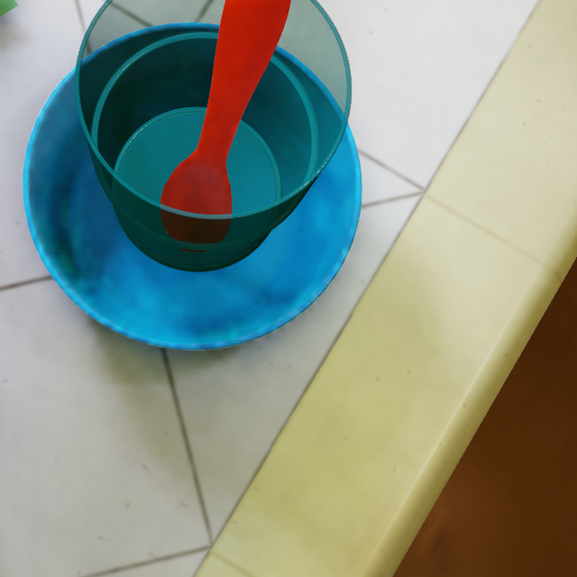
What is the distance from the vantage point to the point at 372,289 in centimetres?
84.2

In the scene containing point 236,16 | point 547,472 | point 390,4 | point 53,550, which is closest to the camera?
point 236,16

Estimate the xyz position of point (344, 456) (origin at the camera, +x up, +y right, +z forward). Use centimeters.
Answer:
(-6.0, 2.0, 82.7)

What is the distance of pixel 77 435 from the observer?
2.695 ft

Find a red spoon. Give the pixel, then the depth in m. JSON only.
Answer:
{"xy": [245, 51], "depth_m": 0.748}

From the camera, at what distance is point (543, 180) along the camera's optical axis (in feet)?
2.805

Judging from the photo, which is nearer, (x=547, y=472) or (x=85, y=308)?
(x=85, y=308)

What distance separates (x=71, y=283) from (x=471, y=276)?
146mm

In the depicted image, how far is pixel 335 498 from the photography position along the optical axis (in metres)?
0.823

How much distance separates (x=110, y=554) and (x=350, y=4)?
0.737 ft

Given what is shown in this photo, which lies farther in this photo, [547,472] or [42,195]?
[547,472]

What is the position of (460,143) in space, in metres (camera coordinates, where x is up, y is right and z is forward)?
(0.054, 0.064, 0.857)

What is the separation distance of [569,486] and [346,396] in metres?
0.913

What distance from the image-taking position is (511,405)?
172.9cm

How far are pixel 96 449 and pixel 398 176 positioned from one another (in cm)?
15.0

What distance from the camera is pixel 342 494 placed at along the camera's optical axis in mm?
823

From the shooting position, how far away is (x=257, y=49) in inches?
29.34

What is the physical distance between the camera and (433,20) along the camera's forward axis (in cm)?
86.7
